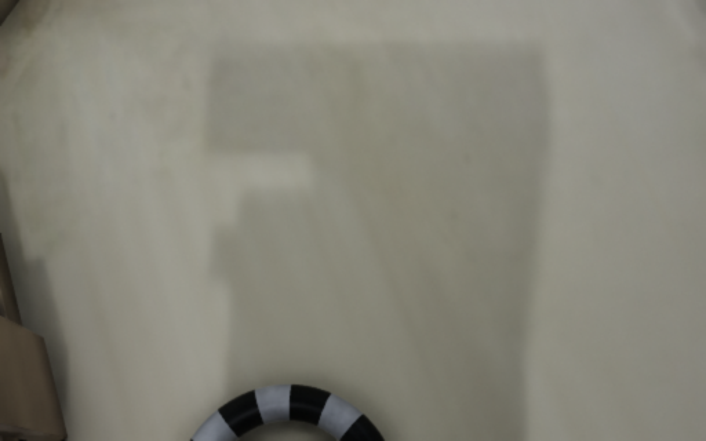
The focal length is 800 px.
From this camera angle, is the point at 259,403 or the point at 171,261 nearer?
the point at 259,403

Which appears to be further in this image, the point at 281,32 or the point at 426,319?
the point at 281,32

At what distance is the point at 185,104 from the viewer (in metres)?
0.257

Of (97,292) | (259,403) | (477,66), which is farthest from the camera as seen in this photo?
(477,66)

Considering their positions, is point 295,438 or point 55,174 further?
point 55,174

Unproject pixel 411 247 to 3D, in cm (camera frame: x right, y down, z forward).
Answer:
(1.7, 0.8, 23.9)

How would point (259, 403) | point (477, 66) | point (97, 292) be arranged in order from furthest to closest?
point (477, 66)
point (97, 292)
point (259, 403)

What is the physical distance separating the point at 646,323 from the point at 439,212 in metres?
0.067

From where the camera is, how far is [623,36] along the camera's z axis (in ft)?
0.856

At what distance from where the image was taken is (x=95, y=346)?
0.758 feet

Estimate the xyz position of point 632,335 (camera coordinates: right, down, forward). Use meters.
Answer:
(0.079, 0.033, 0.228)

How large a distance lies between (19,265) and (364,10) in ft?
0.444

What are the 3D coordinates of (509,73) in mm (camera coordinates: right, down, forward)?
(50, -47, 257)

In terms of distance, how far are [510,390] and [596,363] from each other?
0.026 meters

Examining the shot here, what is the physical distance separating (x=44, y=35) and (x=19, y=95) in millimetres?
23

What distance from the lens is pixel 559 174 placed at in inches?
9.66

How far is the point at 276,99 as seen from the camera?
10.09 inches

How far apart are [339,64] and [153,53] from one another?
0.201ft

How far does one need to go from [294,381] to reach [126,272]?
60 millimetres

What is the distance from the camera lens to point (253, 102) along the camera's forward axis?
10.08 inches

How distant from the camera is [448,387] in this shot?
22.5 cm

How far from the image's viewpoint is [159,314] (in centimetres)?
23.4

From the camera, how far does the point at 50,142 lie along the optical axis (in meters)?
0.253
